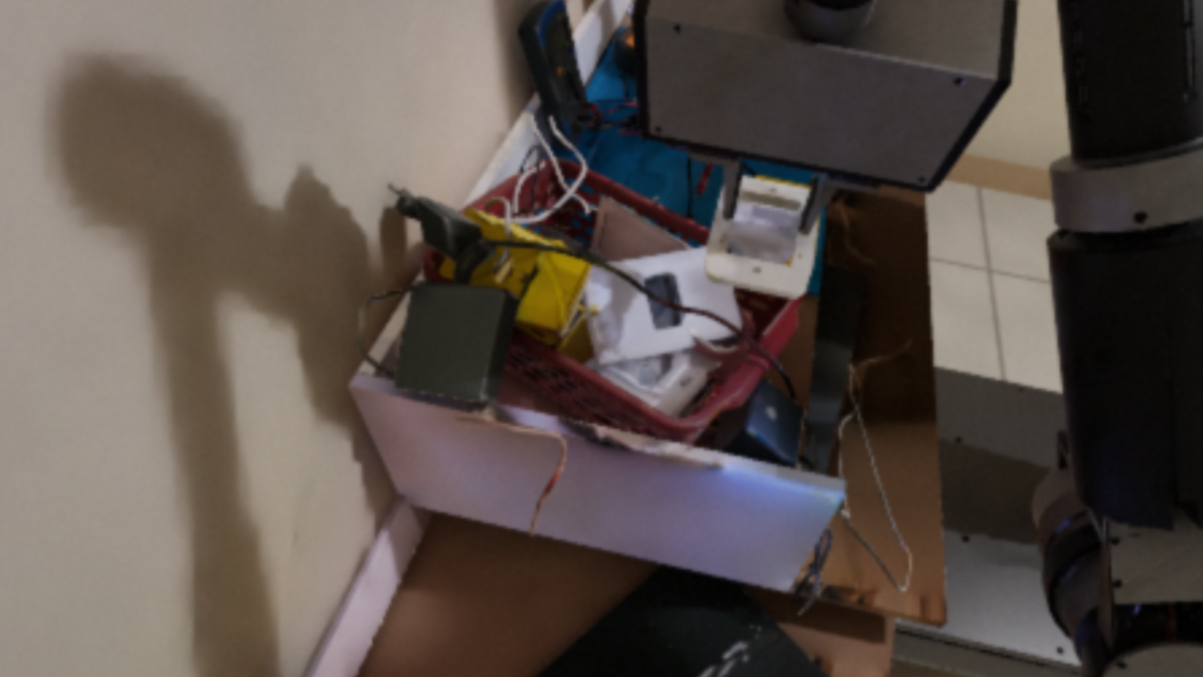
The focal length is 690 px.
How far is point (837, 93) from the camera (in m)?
0.294
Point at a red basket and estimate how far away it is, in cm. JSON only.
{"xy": [729, 397], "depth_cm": 46.8}
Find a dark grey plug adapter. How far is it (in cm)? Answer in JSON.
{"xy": [459, 244], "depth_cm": 46.8}
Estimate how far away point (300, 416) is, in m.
0.435
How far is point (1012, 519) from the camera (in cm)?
109.4
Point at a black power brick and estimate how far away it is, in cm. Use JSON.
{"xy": [443, 351], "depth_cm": 45.7}
